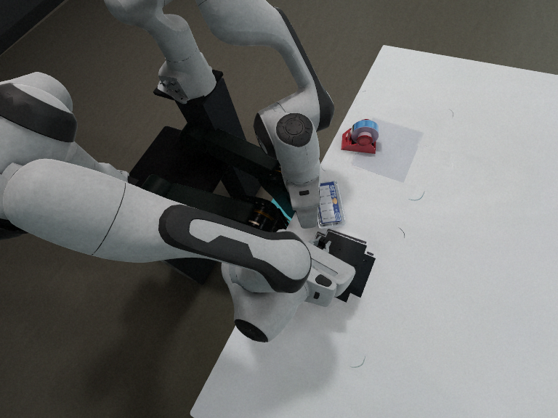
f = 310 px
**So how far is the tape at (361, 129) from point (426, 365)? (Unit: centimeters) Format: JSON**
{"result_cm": 57.7}

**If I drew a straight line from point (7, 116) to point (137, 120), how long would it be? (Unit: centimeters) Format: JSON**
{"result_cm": 198.2}

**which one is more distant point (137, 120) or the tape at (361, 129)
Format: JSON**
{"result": "point (137, 120)"}

